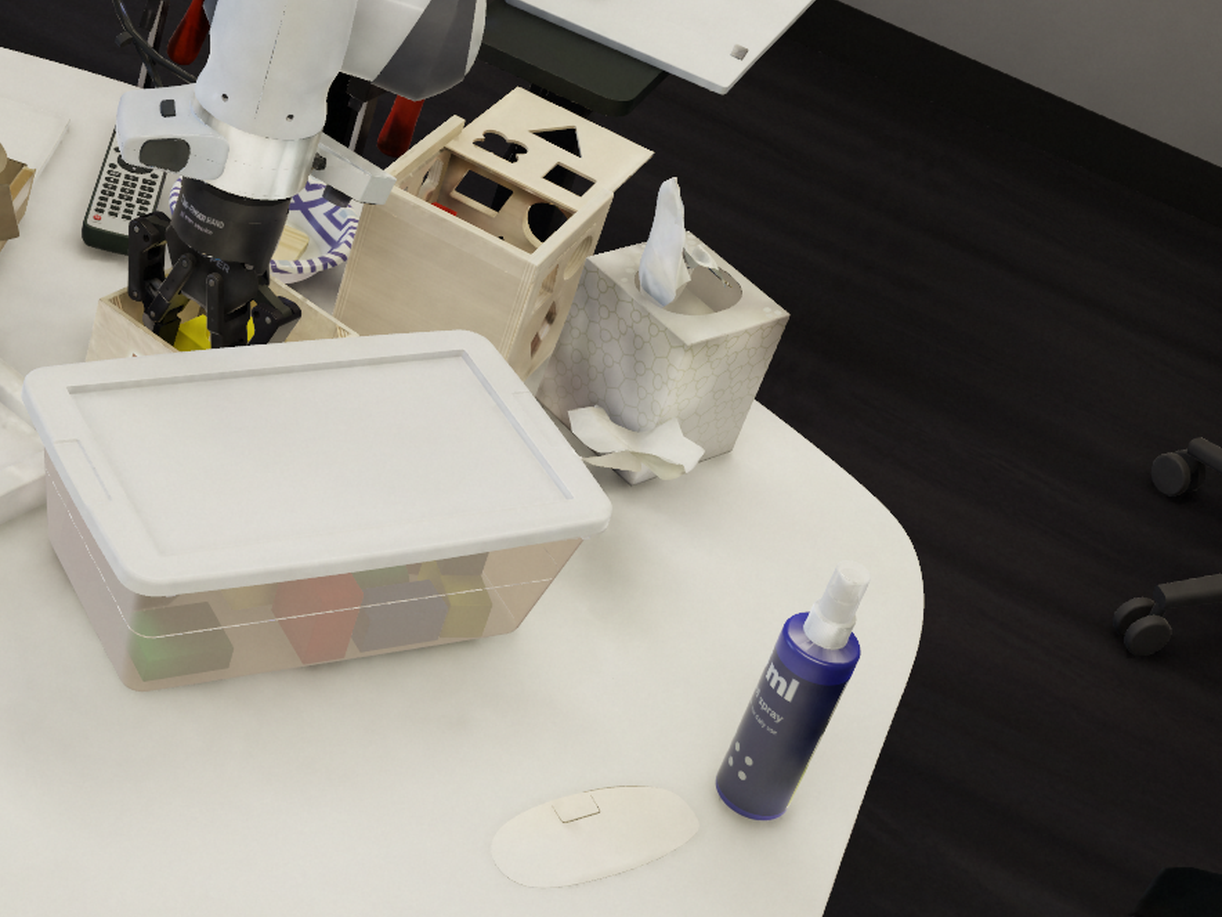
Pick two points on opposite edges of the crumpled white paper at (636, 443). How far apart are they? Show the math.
Physical size: about 9.6 cm
Endpoints: (573, 433), (703, 454)
Apparent size = sqrt((703 - 573)^2 + (454 - 433)^2) = 132 px
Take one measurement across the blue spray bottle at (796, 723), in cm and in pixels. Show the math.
Physical size: about 4.9 cm
Endpoints: (749, 701), (822, 736)
Apparent size = sqrt((822 - 749)^2 + (736 - 701)^2) = 81 px
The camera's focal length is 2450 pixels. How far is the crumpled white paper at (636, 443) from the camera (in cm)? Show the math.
Distance from the camera = focal length * physical size / apparent size = 2450 * 9.6 / 132 = 178.2 cm
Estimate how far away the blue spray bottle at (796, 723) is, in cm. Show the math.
Distance from the camera = focal length * physical size / apparent size = 2450 * 4.9 / 81 = 148.2 cm
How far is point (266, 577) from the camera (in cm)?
142.8
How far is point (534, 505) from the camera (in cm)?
154.2
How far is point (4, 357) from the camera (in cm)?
171.8
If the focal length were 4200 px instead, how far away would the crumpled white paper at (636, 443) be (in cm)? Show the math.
Distance from the camera = focal length * physical size / apparent size = 4200 * 9.6 / 132 = 305.5 cm
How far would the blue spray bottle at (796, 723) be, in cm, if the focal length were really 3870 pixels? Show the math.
Distance from the camera = focal length * physical size / apparent size = 3870 * 4.9 / 81 = 234.1 cm
